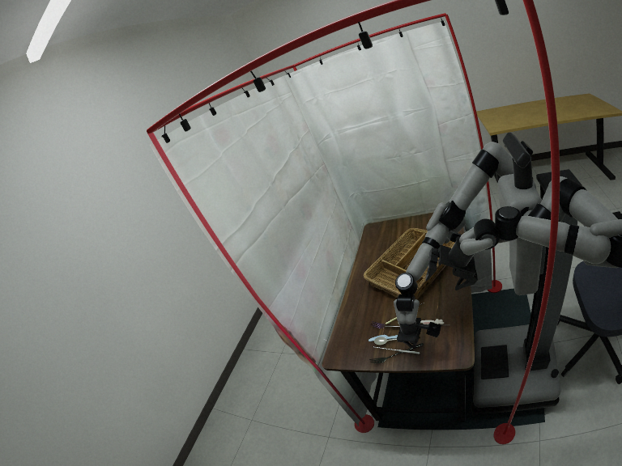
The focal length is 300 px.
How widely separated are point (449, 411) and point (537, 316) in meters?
0.65

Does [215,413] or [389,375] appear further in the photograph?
[215,413]

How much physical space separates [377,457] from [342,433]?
275 millimetres

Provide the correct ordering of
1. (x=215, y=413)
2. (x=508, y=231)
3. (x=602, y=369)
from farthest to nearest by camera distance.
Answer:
1. (x=215, y=413)
2. (x=602, y=369)
3. (x=508, y=231)

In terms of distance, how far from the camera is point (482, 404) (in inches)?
45.36

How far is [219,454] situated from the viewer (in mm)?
1623

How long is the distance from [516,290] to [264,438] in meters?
1.72

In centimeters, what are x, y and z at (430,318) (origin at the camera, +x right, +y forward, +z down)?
(47.5, 110.3, 34.0)

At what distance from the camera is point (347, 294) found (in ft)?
4.66

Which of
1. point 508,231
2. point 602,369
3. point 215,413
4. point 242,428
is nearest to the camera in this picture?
point 508,231

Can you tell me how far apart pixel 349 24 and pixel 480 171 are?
718 mm

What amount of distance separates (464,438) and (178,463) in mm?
1886

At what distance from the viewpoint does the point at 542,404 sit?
1.02 metres

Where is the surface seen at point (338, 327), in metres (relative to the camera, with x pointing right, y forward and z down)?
(0.119, 1.277, 0.414)

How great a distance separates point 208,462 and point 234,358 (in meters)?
0.91

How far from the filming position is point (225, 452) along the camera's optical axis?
1.62 meters

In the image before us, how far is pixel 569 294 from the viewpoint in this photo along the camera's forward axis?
58.07 inches

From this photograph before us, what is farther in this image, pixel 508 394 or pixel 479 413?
pixel 479 413

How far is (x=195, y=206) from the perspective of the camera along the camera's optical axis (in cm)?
75.0

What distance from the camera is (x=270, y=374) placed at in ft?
6.89

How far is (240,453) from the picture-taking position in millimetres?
1590

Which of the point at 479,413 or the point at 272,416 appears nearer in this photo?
the point at 479,413

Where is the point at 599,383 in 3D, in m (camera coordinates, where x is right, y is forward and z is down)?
(1.572, 0.948, 0.822)
